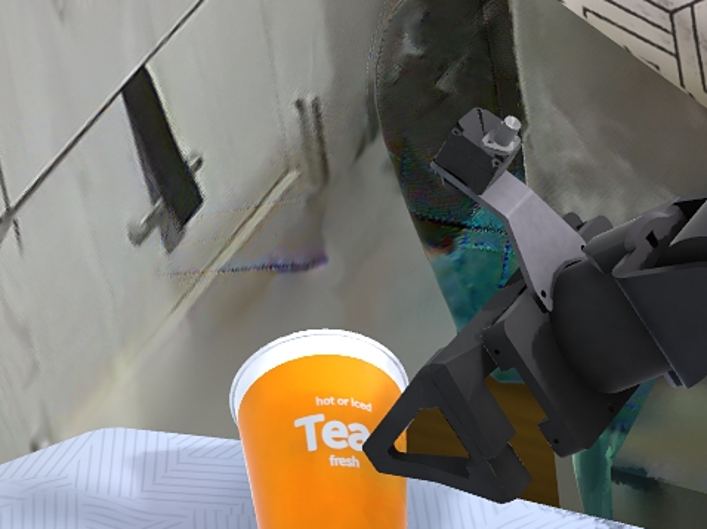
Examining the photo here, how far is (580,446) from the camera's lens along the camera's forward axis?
1029 mm

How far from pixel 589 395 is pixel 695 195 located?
9.4cm

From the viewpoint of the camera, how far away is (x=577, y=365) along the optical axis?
1.038m

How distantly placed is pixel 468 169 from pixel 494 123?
24 mm

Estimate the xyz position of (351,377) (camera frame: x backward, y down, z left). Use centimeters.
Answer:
(-117.0, 5.3, 0.1)

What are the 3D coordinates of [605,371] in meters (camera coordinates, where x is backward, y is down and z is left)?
(-1.035, 0.044, -0.104)

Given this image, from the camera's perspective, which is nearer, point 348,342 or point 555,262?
point 555,262

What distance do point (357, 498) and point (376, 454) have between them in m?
0.044

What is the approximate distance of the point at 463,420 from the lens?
1.023m

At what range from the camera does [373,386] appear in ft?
3.851

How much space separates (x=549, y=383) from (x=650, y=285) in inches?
2.62

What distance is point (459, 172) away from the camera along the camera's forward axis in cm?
104.2

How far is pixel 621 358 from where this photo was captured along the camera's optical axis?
102.6 centimetres

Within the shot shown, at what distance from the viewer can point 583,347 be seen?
1032mm

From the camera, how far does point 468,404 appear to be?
102.3cm

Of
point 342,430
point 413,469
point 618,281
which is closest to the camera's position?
point 618,281

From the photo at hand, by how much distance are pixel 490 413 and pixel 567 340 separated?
0.144 feet

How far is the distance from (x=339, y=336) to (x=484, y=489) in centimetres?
17.1

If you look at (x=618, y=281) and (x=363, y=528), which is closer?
(x=618, y=281)

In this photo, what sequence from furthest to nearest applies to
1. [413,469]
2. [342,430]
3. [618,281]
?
1. [342,430]
2. [413,469]
3. [618,281]

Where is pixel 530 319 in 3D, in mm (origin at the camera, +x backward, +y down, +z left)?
(-1033, 23, -73)

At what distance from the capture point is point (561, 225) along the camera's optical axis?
1.064 metres

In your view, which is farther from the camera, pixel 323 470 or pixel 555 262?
pixel 323 470
